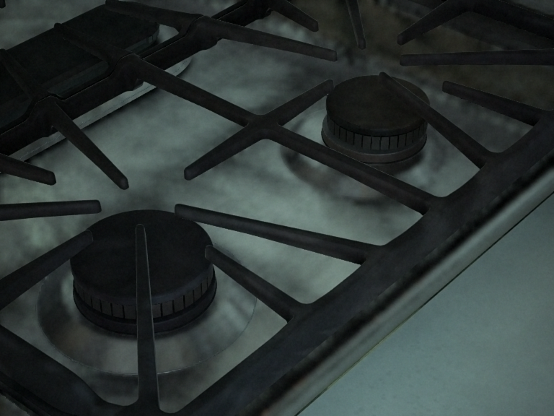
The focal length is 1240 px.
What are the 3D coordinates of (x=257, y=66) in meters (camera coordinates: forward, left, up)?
(1.036, 0.016, 0.118)

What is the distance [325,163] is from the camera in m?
0.797

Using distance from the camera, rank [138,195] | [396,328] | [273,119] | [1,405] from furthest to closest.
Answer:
[138,195] → [273,119] → [396,328] → [1,405]

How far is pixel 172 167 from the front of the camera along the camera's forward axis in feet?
3.011

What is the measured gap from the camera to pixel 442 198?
755 millimetres

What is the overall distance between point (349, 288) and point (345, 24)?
0.415 meters

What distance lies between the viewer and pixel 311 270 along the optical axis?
0.822 m

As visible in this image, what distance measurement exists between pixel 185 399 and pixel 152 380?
0.102 metres

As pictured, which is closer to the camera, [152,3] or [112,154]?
[112,154]

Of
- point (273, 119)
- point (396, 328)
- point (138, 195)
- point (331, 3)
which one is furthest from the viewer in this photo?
point (331, 3)

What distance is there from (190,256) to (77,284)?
7.1cm

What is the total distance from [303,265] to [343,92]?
163mm

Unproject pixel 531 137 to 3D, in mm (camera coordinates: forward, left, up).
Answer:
(813, -167, 46)

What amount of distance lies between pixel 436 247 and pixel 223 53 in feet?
1.209

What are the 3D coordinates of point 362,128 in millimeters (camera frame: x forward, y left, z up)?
(888, -61, 57)

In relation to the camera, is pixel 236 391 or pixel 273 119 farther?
pixel 273 119

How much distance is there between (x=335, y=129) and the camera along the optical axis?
908mm

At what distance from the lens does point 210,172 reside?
91.3 centimetres

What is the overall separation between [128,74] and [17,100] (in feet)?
0.319

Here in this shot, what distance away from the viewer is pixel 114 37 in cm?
100.4

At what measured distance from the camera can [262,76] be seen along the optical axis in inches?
40.31

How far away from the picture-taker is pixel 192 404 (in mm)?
617
